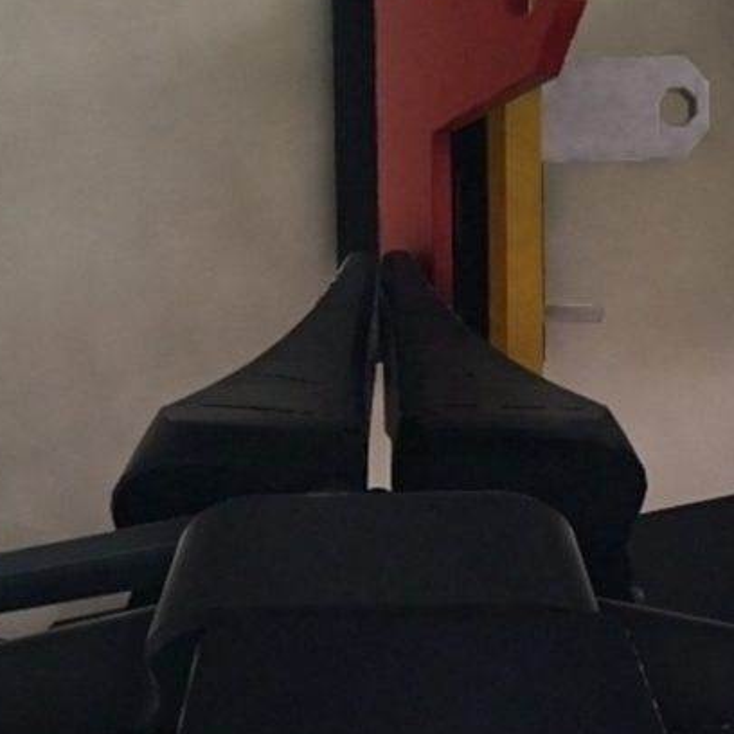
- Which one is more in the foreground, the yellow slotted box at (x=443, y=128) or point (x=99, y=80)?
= yellow slotted box at (x=443, y=128)
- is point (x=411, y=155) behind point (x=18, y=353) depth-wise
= No.
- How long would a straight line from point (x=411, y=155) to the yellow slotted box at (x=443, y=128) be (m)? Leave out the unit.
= 0.017
